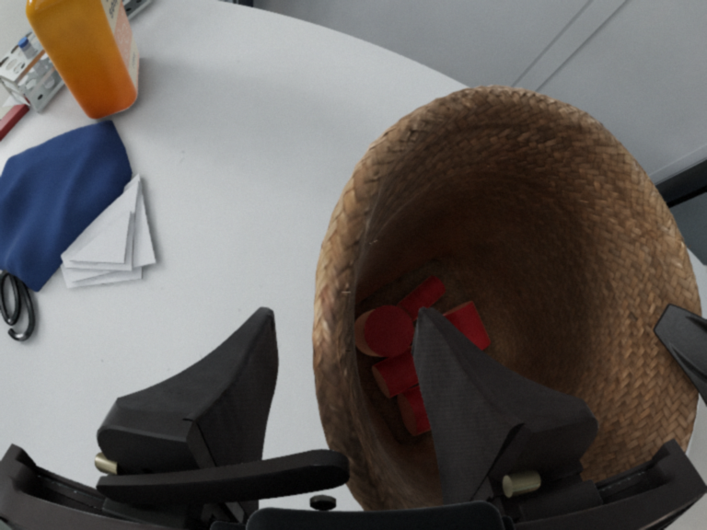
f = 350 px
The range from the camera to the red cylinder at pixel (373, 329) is 29 cm.
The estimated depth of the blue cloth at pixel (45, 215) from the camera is 27 cm.
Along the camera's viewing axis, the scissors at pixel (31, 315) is 26 cm out.
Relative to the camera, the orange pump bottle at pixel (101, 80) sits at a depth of 27 cm.
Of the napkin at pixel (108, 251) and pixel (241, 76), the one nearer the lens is the napkin at pixel (108, 251).
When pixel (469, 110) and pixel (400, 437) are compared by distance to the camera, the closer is pixel (469, 110).
